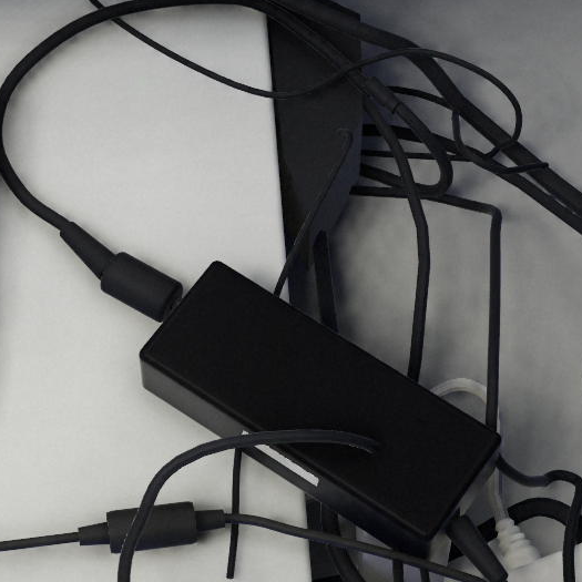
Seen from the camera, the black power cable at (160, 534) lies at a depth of 828 mm.
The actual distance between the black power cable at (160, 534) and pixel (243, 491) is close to 41 mm.
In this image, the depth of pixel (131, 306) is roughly 887 mm.
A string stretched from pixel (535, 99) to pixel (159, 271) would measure 213 mm.
